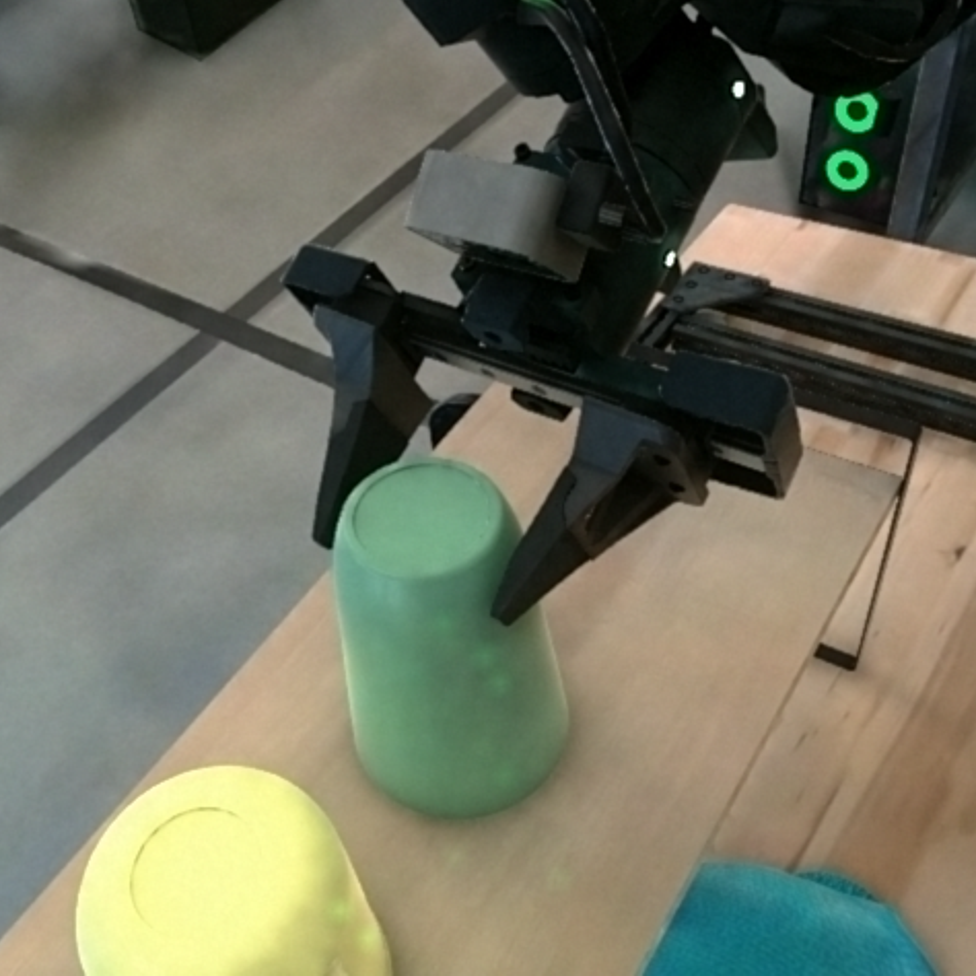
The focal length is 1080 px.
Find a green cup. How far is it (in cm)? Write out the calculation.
Pixel: (460, 729)
Edges: (344, 661), (545, 615)
Apparent size = sqrt((545 - 344)^2 + (661 - 615)^2) = 206 px
True size ≈ 7.0 cm
Distance from the camera = focal length * true size / apparent size = 1080 * 7.0 / 206 = 36.7 cm
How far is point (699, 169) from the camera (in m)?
0.35
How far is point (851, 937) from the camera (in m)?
0.46
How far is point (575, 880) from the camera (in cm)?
37.6
